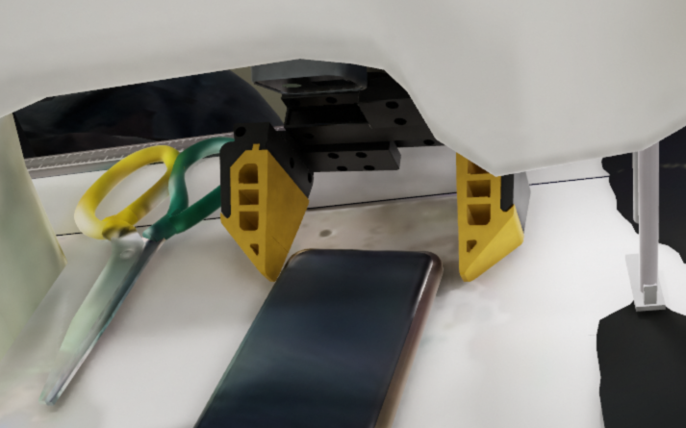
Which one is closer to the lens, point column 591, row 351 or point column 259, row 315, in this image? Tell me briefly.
Closer: point column 591, row 351
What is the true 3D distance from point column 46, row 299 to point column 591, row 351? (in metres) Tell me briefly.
approx 0.286 m
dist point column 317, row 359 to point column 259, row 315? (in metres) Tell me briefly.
That's roughly 0.045 m.
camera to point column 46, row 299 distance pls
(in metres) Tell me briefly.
0.433 m or so.
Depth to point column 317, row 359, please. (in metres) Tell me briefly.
About 0.331 m from the camera.
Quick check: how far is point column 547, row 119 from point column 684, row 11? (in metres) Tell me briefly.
0.050 m or so.
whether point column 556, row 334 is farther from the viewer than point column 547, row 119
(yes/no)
yes
